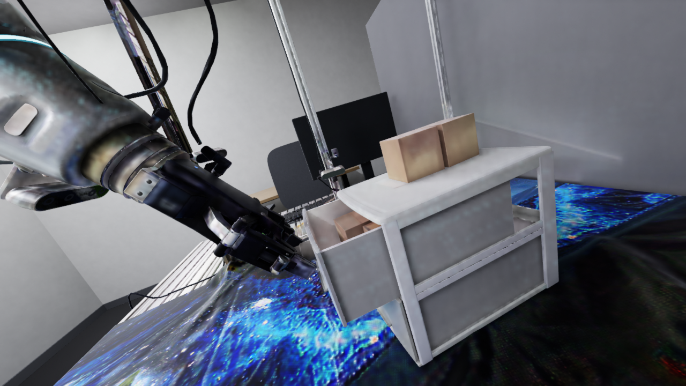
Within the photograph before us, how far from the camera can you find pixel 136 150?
0.610 ft

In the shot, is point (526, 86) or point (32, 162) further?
point (526, 86)

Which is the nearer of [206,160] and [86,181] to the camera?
[86,181]

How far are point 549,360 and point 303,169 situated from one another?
1689 mm

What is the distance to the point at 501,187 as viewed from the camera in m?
0.237

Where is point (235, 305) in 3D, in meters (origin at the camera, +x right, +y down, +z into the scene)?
(-0.246, 0.257, 0.468)

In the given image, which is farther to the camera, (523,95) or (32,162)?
(523,95)

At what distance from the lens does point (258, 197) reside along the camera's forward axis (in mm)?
2033

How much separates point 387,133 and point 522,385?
43.19 inches

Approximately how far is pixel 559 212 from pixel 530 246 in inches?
10.31

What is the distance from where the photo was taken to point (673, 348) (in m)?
0.196

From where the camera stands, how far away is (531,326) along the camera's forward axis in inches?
9.85

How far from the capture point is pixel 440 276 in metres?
0.229

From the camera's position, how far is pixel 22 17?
17.1 centimetres

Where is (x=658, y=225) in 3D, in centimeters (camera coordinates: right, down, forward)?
(50.4, 5.3, 32.8)

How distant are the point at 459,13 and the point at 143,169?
898 mm

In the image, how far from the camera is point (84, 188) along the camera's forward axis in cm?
23.0
